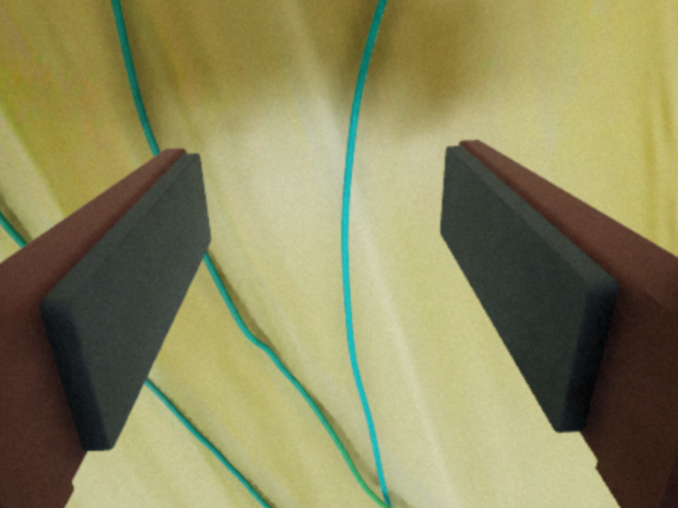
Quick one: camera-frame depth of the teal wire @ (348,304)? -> approximately 17.1 centimeters
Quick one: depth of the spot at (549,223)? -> approximately 6.3 centimeters
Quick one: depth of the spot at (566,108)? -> approximately 14.9 centimeters
